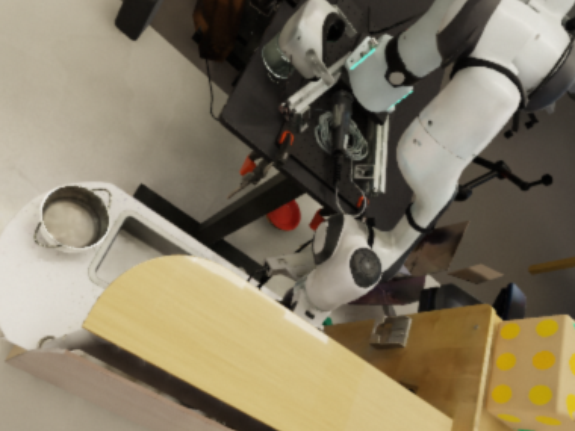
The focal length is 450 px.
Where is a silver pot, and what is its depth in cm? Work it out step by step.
Position in the image: (80, 220)
Opposite edges: (39, 213), (110, 224)
Apparent size = √((110 − 39)² + (224 − 213)²) = 72 px
Actual size ≈ 13.7 cm
Distance from the camera = focal length × actual size / apparent size = 450 × 13.7 / 72 = 85.6 cm
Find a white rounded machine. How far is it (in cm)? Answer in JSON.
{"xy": [312, 15], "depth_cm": 96.1}
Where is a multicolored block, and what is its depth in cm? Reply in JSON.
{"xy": [536, 356], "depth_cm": 75.6}
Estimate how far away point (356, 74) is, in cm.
112.1
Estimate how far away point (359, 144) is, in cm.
115.7
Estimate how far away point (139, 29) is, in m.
1.653
